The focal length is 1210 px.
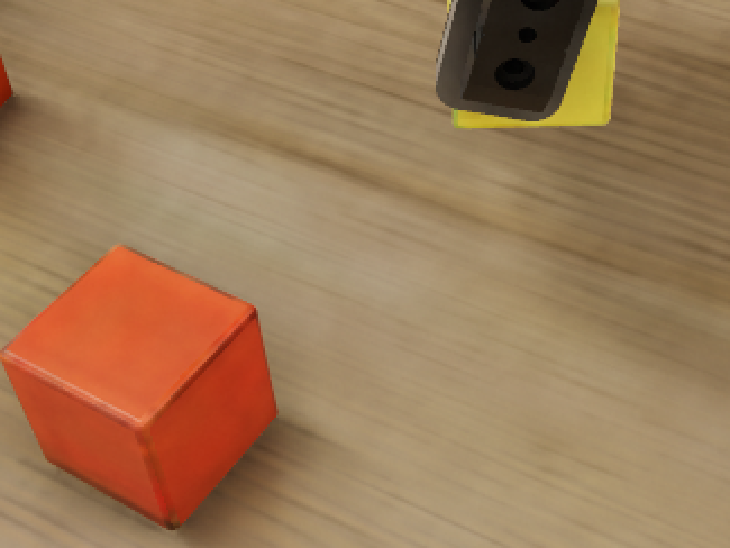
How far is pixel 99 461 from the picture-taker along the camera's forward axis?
0.659ft

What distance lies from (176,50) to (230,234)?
0.211 feet

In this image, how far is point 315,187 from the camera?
25.9 centimetres

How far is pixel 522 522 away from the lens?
202 millimetres

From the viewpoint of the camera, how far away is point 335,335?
0.231m

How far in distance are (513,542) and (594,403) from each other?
32 mm

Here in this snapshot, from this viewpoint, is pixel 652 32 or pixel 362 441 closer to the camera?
pixel 362 441

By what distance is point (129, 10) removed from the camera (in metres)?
0.305

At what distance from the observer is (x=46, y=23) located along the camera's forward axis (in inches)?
11.92

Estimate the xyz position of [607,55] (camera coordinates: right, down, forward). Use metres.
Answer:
(0.042, -0.038, 0.206)

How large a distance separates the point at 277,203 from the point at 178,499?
0.077 m

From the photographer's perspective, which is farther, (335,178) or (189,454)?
(335,178)

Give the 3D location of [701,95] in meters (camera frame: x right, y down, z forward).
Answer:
(0.077, -0.041, 0.273)

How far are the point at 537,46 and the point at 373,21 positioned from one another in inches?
4.49

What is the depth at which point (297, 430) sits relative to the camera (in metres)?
0.217

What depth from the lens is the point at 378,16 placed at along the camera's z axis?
0.298 meters

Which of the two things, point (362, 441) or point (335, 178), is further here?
point (335, 178)
